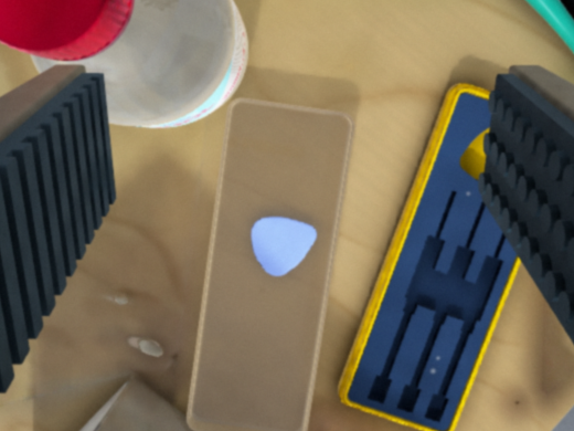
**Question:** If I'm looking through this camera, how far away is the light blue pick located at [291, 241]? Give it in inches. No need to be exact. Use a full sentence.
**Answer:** Relative to the camera, the light blue pick located at [291, 241] sits at a depth of 13 in.

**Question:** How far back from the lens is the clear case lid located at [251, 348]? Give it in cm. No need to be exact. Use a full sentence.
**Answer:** From where the picture was taken, the clear case lid located at [251, 348] is about 35 cm away.

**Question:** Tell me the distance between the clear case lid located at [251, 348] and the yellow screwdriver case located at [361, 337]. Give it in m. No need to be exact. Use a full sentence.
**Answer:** The distance separating the clear case lid located at [251, 348] and the yellow screwdriver case located at [361, 337] is roughly 0.06 m.

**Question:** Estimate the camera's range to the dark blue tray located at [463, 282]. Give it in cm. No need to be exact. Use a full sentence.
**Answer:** The dark blue tray located at [463, 282] has a depth from the camera of 34 cm.

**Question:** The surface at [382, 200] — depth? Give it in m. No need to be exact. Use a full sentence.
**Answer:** In camera coordinates, the surface at [382, 200] has a depth of 0.34 m.

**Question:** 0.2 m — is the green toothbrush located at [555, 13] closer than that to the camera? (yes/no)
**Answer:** No

